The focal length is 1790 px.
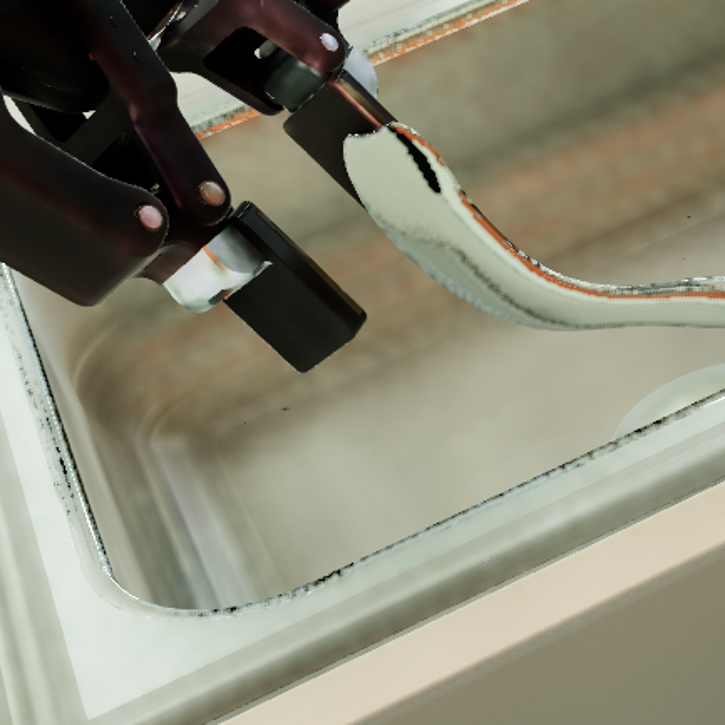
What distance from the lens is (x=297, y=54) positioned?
0.404 m

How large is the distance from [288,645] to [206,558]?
22.0 cm

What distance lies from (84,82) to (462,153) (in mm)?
396

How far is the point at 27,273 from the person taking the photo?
359mm

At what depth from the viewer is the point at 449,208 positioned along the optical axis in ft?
1.331

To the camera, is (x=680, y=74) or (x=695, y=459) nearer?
(x=695, y=459)

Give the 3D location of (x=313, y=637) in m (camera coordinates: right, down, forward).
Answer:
(-0.012, 0.066, 0.433)

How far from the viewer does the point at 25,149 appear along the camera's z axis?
0.340 meters

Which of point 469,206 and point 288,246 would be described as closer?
point 288,246

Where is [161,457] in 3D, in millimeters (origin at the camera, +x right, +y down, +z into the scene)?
(-80, 38, 713)

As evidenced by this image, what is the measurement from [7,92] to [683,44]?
1.480 ft

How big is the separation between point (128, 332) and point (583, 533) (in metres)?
0.340

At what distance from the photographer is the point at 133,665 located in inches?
17.57

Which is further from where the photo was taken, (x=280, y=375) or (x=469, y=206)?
(x=280, y=375)

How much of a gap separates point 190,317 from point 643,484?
0.338 metres

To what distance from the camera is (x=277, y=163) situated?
72.8cm

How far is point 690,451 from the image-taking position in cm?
44.7

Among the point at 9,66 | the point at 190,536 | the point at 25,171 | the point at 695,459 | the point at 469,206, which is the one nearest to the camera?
the point at 25,171

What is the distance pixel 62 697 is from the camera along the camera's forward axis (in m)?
0.444

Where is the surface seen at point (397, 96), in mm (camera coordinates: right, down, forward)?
(14, -109, 731)

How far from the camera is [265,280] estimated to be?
37.9 centimetres

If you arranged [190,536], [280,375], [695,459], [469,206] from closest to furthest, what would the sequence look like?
[469,206] < [695,459] < [190,536] < [280,375]

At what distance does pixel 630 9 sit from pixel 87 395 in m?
0.276
